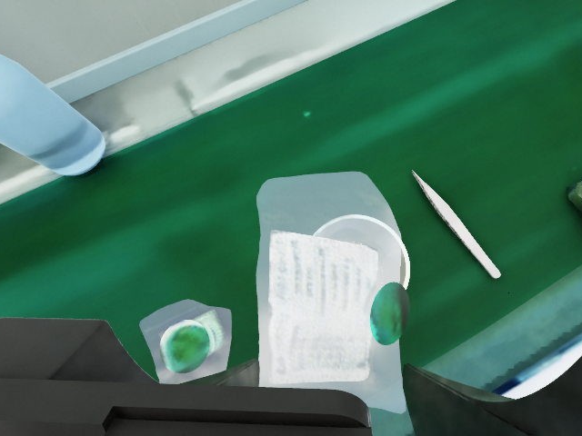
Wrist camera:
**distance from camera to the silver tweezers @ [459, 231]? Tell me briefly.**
0.264 m, roughly.

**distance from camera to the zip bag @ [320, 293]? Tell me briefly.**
0.160 m, roughly.

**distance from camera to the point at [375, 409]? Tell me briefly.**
0.238 m, roughly.

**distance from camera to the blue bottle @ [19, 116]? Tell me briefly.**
0.235 m, roughly.

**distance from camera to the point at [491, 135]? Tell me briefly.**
0.292 m, roughly.

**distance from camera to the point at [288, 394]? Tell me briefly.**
0.038 m, roughly.

